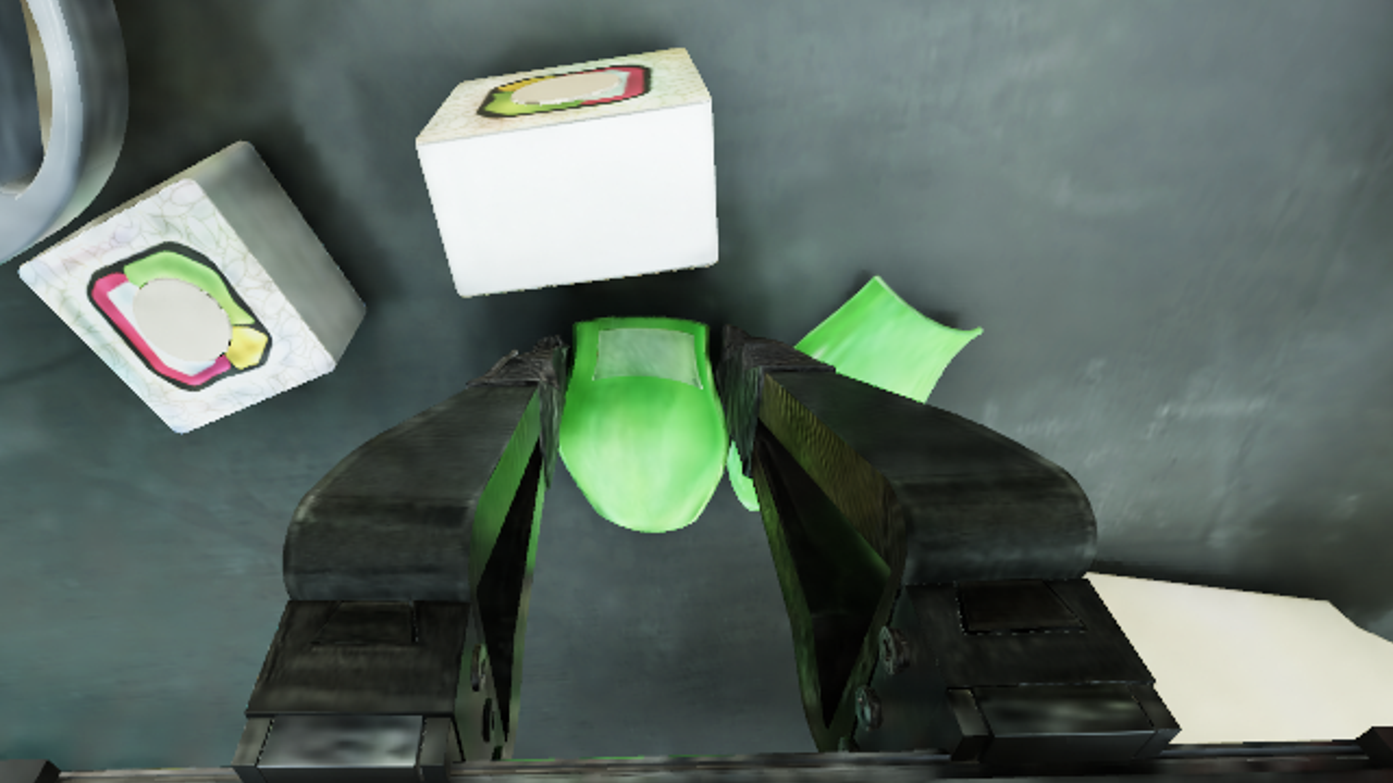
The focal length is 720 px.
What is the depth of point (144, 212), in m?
0.109
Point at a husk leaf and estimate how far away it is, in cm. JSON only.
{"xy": [651, 442], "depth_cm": 16.0}
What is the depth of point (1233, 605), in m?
0.176
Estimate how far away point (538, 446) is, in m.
0.131
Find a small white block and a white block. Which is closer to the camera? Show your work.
Small white block: at (590, 146), depth ≈ 8.9 cm
White block: at (249, 322), depth ≈ 12.1 cm
Compare the depths: 8.9 < 12.1
Closer: small white block
